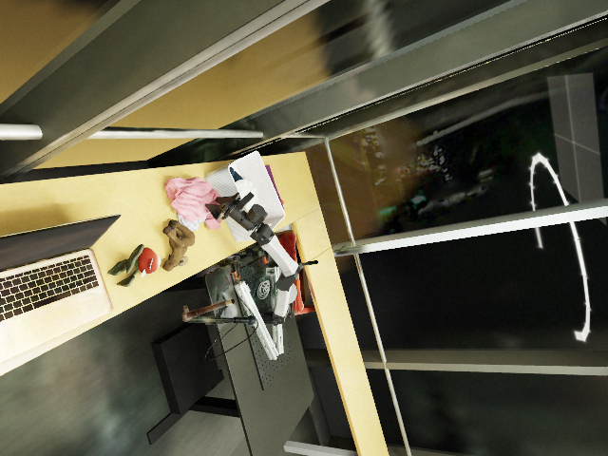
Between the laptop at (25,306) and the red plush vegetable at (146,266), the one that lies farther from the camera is the red plush vegetable.
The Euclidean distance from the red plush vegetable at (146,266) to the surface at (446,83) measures 2.08 metres.
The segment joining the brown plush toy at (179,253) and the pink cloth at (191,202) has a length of 0.21 metres.
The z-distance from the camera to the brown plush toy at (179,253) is 1.22 metres.
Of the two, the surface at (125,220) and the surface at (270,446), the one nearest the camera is the surface at (125,220).
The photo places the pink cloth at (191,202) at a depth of 1.28 metres.
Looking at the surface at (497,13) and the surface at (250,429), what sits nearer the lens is the surface at (497,13).
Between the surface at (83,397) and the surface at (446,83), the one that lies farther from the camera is the surface at (446,83).
